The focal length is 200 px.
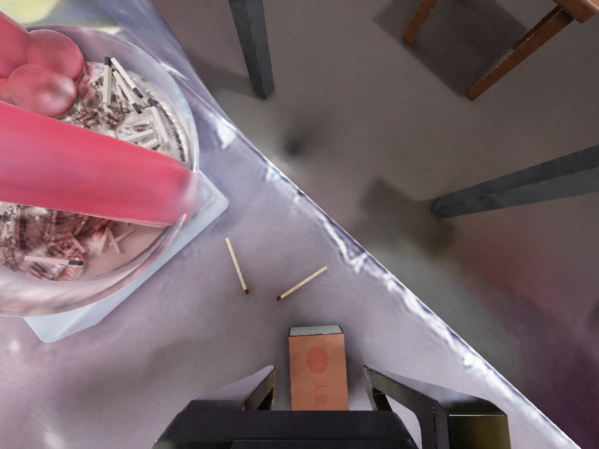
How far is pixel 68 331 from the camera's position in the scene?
0.376ft

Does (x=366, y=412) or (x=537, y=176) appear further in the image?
(x=537, y=176)

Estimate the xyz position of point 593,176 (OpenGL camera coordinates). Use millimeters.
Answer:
(390, 64, -264)

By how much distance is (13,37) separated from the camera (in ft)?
0.302

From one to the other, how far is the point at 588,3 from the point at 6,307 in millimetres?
818

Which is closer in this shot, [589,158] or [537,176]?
[589,158]

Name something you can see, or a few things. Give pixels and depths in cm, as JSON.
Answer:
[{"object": "orange brown matchbox", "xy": [312, 393], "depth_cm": 12.2}, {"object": "low stool", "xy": [568, 14], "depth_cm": 38.3}, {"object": "red rod", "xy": [48, 157], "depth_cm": 4.5}]

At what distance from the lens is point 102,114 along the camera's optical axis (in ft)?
0.360

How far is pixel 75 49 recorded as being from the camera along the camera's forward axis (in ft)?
0.338

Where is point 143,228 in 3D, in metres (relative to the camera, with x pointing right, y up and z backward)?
(-0.083, -0.002, -0.105)

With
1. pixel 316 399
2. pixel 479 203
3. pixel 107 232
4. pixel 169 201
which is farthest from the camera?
pixel 479 203

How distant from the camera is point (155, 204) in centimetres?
7.7

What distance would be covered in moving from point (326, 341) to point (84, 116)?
0.616 feet

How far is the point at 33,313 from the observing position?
0.291ft

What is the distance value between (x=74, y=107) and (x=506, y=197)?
58.0cm

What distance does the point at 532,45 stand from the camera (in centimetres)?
44.1

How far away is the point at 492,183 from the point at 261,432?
552mm

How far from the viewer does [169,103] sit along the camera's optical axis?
0.113 m
